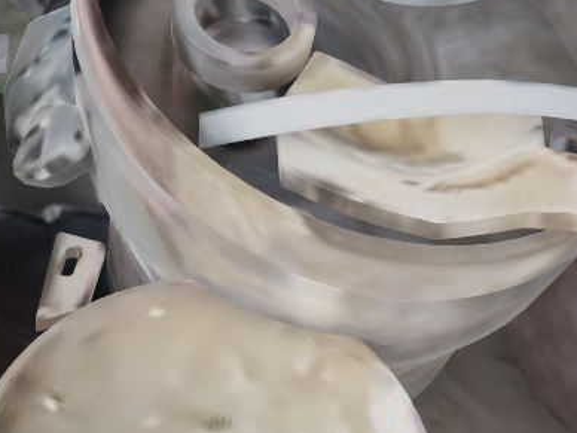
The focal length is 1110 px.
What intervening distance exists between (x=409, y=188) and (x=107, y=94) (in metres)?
0.073

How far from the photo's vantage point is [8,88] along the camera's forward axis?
0.312m

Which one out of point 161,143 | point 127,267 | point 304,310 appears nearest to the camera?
point 161,143

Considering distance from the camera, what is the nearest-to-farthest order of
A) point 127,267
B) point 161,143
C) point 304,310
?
point 161,143 → point 304,310 → point 127,267

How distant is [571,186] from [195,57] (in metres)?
0.095

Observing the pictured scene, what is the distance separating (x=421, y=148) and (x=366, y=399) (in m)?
0.065

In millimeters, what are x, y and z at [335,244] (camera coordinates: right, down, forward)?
(10, 6, 236)

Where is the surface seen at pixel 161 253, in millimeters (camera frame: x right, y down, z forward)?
(-31, 9, 274)

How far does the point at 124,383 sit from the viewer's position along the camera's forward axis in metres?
0.254

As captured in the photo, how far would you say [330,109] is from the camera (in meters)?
0.255

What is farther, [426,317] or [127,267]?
[127,267]

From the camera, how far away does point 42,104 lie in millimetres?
296

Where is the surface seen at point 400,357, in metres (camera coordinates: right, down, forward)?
(0.029, 0.037, 0.286)

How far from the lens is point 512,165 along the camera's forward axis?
25.8 centimetres

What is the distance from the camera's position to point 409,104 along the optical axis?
0.253 meters

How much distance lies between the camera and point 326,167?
10.26 inches

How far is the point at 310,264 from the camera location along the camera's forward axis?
0.244 meters

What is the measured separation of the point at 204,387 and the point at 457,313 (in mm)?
63

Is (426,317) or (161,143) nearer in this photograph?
(161,143)

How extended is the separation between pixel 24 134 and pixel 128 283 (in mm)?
62

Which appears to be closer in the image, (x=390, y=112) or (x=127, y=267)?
(x=390, y=112)

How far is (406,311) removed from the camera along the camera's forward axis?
0.262 meters
